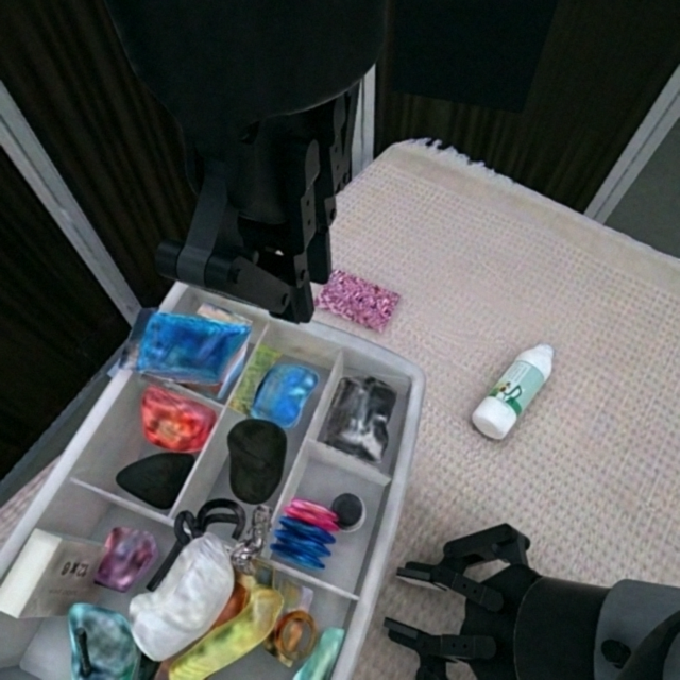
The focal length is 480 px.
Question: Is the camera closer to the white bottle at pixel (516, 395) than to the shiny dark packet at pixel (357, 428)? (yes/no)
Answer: no

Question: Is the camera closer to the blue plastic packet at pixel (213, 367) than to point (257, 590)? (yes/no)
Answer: no

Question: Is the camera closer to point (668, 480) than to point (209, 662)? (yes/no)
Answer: no

